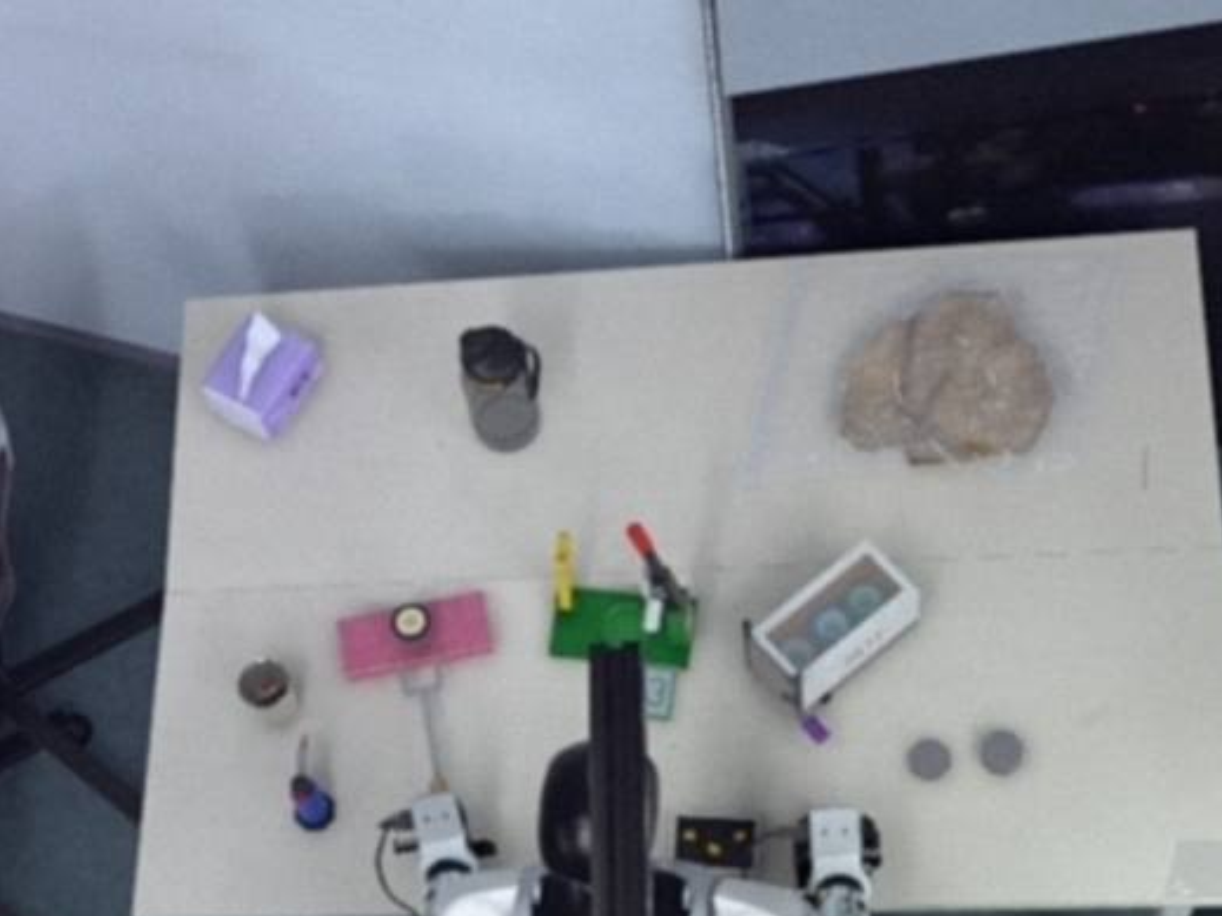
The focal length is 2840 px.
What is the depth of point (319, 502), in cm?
331.0
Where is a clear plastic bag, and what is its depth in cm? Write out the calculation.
Position in the image: (964, 396)
Edge pixels: (765, 367), (1101, 367)
Span in the image = 1101 − 765 = 336 px
True span ≈ 37.6 cm
Depth = focal length × true span ÷ span in the image = 2840 × 37.6 ÷ 336 = 317.8 cm
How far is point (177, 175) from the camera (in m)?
3.722
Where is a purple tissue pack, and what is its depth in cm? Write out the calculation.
Position in the image: (260, 399)
Edge pixels: (230, 423), (291, 332)
Span in the image = √((291 − 230)² + (423 − 332)²) = 110 px
True span ≈ 12.9 cm
Depth = focal length × true span ÷ span in the image = 2840 × 12.9 ÷ 110 = 333.1 cm
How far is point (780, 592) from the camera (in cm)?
317.5
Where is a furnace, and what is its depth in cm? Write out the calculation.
Position in the image: (862, 606)
Edge pixels: (774, 691), (897, 568)
Span in the image = √((897 − 774)² + (691 − 568)²) = 174 px
True span ≈ 18.6 cm
Depth = focal length × true span ÷ span in the image = 2840 × 18.6 ÷ 174 = 303.6 cm
